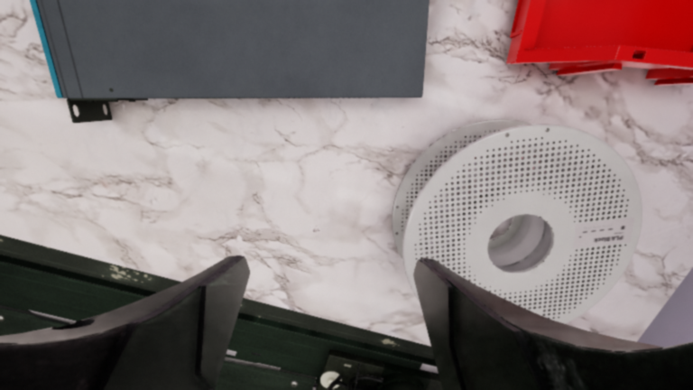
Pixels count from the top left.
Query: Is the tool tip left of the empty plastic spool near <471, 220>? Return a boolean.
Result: True
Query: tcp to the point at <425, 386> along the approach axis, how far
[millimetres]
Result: 18
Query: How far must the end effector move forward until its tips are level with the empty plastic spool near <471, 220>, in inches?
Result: 3.2
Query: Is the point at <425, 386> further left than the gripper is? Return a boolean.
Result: False
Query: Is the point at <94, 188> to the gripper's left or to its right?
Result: left
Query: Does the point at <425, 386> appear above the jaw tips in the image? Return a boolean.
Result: False
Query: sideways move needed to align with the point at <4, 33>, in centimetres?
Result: left 29.3
